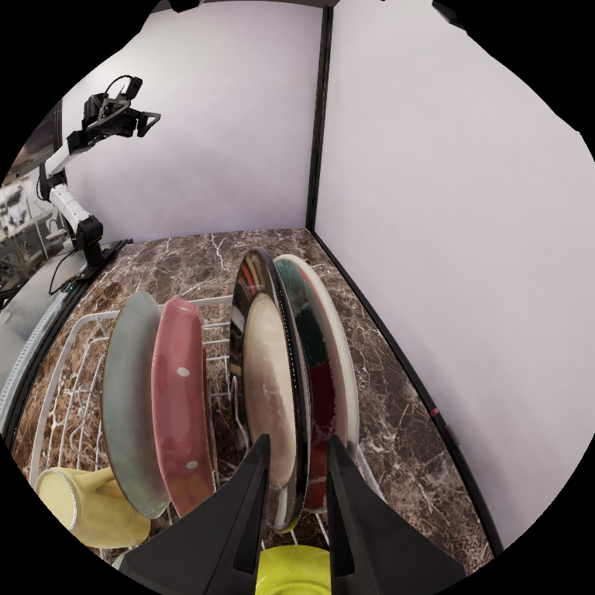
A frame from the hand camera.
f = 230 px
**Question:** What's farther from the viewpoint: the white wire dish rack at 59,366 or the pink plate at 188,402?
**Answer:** white wire dish rack

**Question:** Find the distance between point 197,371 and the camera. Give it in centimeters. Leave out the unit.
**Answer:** 10.9

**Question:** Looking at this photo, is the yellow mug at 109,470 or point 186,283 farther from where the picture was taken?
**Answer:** point 186,283

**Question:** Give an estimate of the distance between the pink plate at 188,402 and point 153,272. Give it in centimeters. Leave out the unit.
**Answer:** 55.1

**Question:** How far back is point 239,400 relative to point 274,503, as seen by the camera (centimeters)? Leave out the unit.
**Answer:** 12.8

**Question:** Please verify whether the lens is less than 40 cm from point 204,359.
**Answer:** yes

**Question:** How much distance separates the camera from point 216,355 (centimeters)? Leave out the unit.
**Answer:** 33.5

